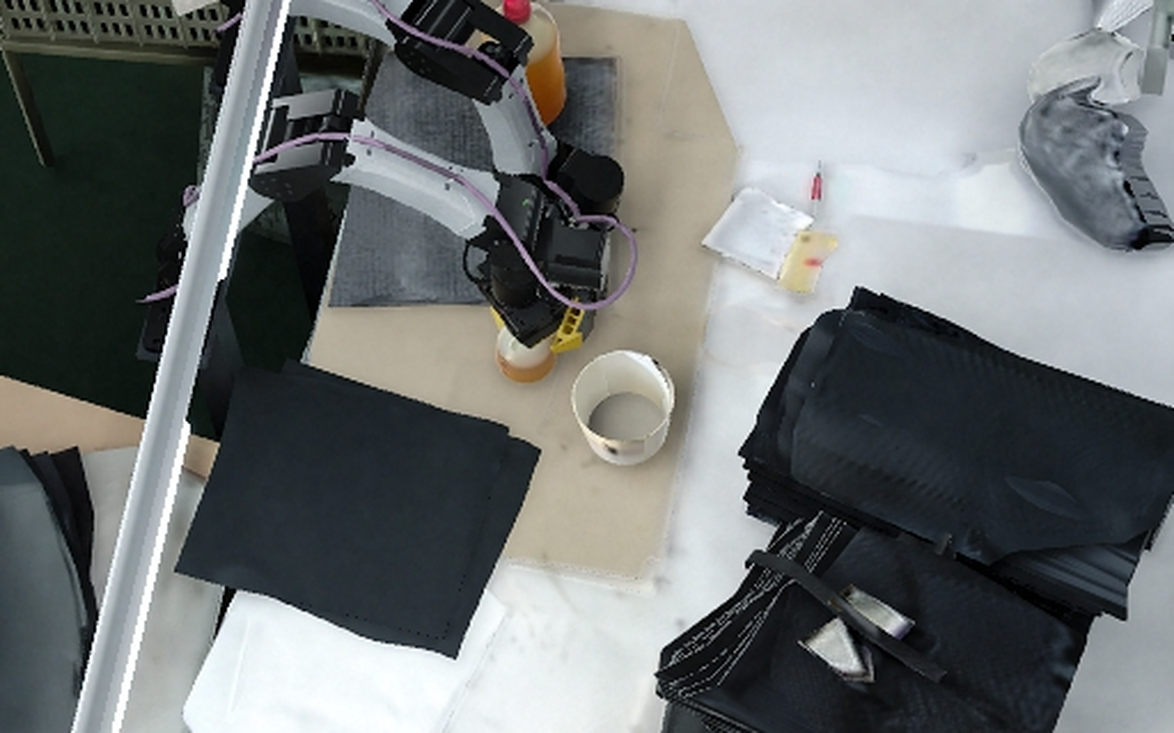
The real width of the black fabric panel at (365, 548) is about 0.31 metres.
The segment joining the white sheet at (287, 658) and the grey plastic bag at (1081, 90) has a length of 1.10 metres.
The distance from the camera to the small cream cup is 4.65 metres.
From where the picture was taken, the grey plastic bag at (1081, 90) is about 4.69 metres away.
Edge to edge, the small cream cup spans 0.11 metres.
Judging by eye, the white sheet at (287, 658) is 4.56 metres from the camera.
